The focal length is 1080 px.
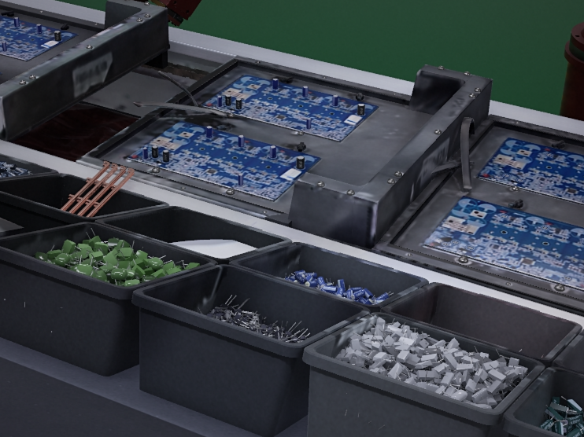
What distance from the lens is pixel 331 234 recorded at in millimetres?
922

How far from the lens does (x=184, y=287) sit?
0.716 meters

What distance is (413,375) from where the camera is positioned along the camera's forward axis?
25.36 inches

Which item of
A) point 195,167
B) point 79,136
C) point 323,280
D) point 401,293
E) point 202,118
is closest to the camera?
point 401,293

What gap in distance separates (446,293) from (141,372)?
26.3 cm

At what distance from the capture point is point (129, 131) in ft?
3.528

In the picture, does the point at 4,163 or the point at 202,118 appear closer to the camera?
the point at 4,163

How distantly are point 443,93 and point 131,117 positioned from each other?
0.385m

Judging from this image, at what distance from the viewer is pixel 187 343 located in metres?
0.655

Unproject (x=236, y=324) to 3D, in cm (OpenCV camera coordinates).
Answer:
(-3.8, 7.3, 74.1)

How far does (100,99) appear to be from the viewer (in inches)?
55.49

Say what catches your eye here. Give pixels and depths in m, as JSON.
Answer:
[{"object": "dark grey tray", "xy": [377, 181], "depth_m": 0.915}]

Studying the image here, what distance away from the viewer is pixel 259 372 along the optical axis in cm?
63.6

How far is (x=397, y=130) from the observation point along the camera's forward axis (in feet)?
3.624

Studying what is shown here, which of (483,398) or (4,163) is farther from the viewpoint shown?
(4,163)

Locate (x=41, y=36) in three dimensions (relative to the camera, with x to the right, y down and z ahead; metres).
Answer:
(-0.302, -0.219, 1.296)

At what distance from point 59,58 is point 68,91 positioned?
0.035 meters

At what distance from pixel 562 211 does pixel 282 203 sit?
0.252 metres
